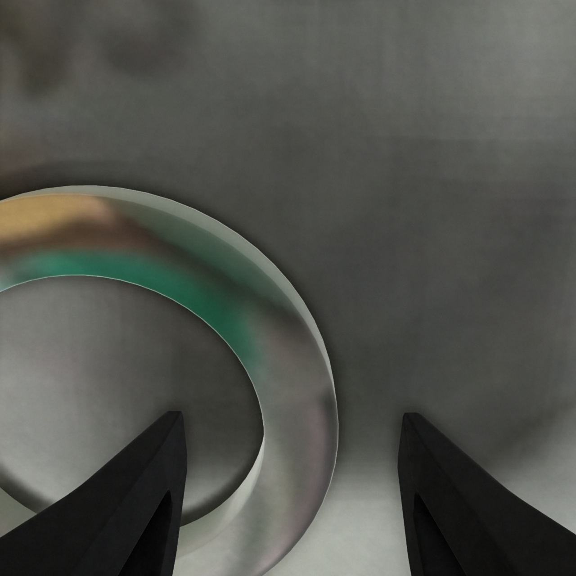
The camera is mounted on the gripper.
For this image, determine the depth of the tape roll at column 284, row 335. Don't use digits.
one hundred three millimetres
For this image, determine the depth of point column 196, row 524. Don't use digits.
one hundred twenty-seven millimetres
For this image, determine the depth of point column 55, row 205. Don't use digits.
ninety-six millimetres
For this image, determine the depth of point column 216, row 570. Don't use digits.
one hundred twenty millimetres
